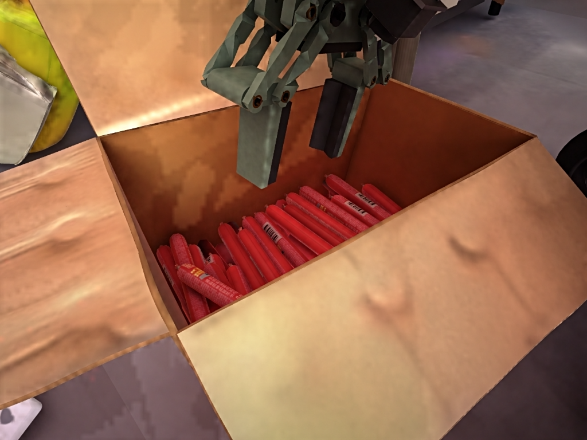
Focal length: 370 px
[request] Distance of the red sausage seen at column 199, row 285 from the lens? Give it in m. A rough figure will do. Just the number.
[reply] 0.34
[request] Tell me the distance from the viewpoint to the spot at column 176, row 113. Give it in m. A rough figure will do. Just the number.
[reply] 0.33
[request] What depth would a depth sensor at the camera report for the spot at column 305, row 35? Give it in m. A rough figure will do. Just the number.
[reply] 0.17
[request] depth from camera for the spot at column 44, row 144
Give it in m. A rough figure will do. Just the number.
[reply] 0.49
[request] Is the spot at column 215, row 103 nearer the camera than the spot at column 220, row 333 is?
[reply] Nope.
[request] The spot at column 280, row 274 and the spot at column 451, row 385: which of them is farther from the lens?
[reply] spot at column 280, row 274
[request] what is distance between the spot at column 451, row 385 and the red sausage seen at column 199, row 285
Give it in m. A rough figure will do. Just the number.
[reply] 0.22
